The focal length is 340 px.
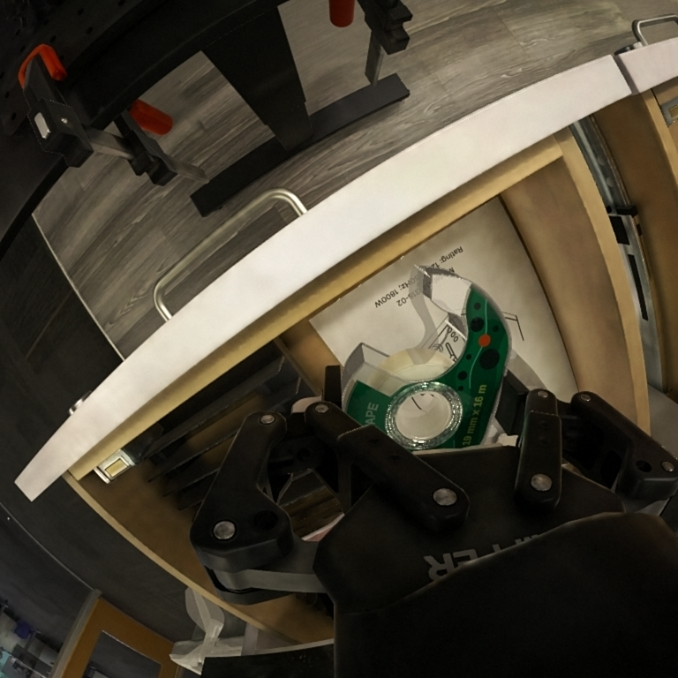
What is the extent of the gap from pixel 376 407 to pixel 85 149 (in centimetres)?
18.9

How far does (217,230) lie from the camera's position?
0.568 feet

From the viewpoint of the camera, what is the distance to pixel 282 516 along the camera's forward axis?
7.0 centimetres

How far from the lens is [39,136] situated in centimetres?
10.1

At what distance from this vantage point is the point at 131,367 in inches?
4.65

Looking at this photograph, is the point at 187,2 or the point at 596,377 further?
the point at 596,377

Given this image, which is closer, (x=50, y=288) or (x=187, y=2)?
(x=187, y=2)

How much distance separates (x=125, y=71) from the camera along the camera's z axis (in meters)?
0.128

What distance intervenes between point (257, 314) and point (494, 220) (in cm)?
16.4

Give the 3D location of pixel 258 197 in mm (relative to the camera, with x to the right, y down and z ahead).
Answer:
(-43, -75, 168)

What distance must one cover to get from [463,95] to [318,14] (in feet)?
1.552

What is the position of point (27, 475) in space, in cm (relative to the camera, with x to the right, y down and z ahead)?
(-19.9, 8.7, 14.4)

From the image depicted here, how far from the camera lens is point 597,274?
0.450ft

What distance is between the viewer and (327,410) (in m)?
0.115

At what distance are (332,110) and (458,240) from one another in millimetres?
700

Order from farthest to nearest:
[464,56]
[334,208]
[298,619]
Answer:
1. [464,56]
2. [298,619]
3. [334,208]

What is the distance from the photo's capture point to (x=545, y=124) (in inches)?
3.49
